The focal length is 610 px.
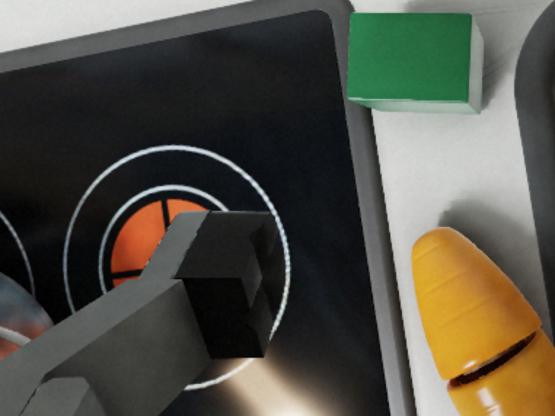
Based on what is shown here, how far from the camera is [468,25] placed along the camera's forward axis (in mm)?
164

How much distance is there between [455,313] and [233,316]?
0.101 m

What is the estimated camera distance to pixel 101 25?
260 millimetres

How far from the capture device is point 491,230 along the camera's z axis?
20.1 centimetres

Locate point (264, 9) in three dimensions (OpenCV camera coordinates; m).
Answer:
(-0.003, -0.073, 0.228)

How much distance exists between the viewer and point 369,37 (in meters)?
0.177

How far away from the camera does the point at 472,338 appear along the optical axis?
17.2cm

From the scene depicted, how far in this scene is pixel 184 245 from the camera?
3.87 inches

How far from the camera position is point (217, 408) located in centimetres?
24.4

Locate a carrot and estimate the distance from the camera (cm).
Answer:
[465, 330], 17.4 cm

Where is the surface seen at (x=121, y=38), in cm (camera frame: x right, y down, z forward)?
(-5.5, -6.5, 25.2)

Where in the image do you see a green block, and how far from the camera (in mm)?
(418, 63), 171 mm

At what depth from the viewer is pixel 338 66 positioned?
0.218 m
